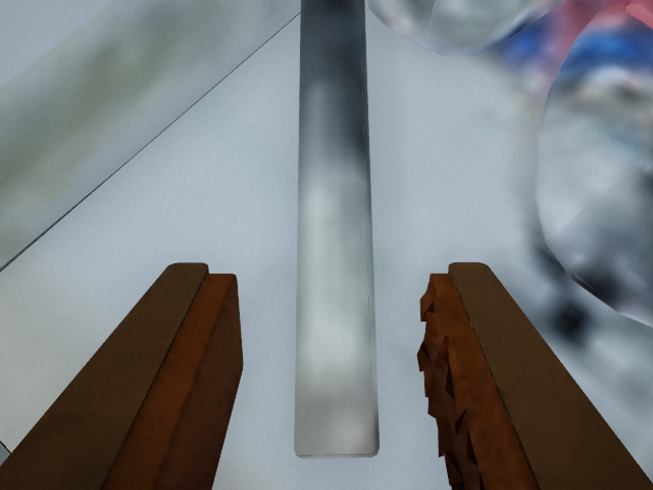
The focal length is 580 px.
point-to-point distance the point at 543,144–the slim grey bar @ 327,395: 44 mm
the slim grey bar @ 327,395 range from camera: 58 mm
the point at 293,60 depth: 85 mm
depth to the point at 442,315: 54 mm
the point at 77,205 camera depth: 78 mm
